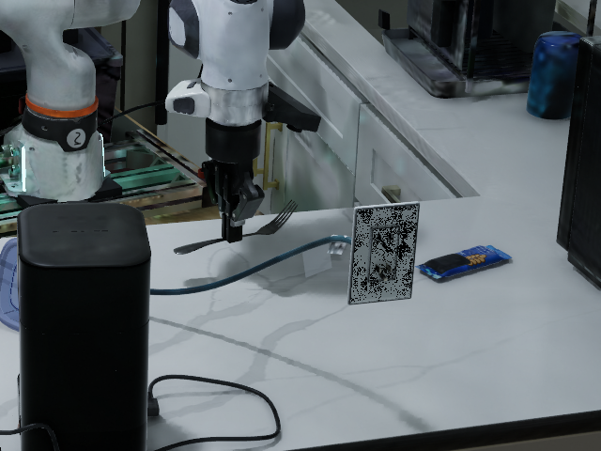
| depth at the black cord @ (154, 412) (centimeters) | 230 |
| Euclidean distance the black cord @ (154, 412) to the spot at pixel (146, 318) (centimeters) | 19 |
| the spot at pixel (146, 318) distance from viewpoint (centimeters) | 214 |
